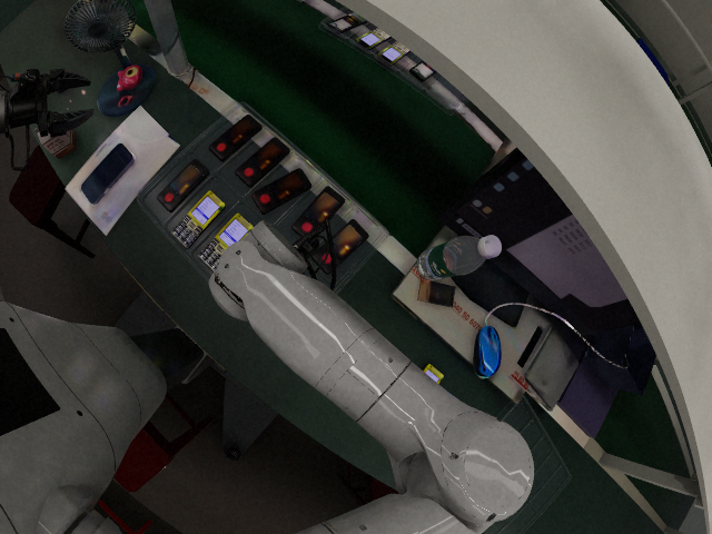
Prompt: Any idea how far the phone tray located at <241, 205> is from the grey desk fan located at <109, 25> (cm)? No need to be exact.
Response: 57 cm.

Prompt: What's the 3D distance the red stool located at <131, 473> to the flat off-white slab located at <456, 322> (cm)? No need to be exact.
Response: 115 cm.

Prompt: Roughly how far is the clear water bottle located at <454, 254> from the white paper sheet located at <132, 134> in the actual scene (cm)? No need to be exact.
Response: 79 cm.

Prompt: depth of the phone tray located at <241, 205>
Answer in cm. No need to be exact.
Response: 65 cm.

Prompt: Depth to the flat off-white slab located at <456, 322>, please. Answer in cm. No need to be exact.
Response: 69 cm.

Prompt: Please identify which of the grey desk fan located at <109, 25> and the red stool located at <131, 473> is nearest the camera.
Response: The grey desk fan.

